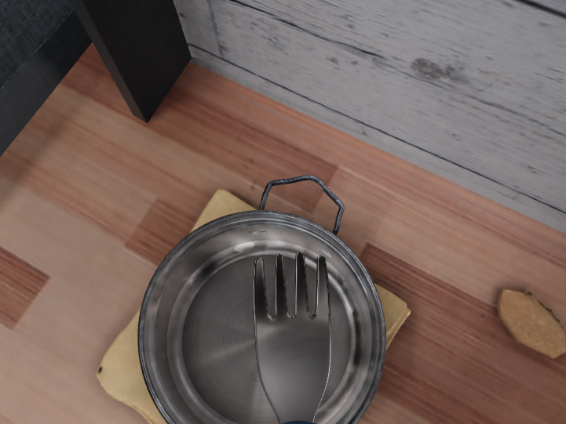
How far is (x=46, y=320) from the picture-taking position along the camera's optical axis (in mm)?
247

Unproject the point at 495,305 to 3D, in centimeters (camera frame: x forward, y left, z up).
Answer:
(24.1, -10.0, -4.4)

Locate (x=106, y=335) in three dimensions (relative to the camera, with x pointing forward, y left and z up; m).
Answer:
(0.244, 0.083, -0.059)

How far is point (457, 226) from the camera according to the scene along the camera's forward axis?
25.5cm

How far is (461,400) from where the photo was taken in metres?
0.228

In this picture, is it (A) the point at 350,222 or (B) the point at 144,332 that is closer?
(B) the point at 144,332

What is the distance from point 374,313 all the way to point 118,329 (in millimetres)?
122

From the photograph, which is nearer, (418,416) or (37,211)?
(418,416)

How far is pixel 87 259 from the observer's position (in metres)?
0.257

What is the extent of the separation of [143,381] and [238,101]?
15.2 centimetres

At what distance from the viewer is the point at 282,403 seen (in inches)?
5.95

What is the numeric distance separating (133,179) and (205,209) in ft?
0.152

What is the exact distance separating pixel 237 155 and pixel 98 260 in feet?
0.290

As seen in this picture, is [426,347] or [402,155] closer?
[426,347]

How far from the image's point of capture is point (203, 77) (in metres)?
0.291

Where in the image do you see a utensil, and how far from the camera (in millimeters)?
(283,346), 161 millimeters

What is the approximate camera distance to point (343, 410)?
8.05 inches

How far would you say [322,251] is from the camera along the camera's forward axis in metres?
0.229
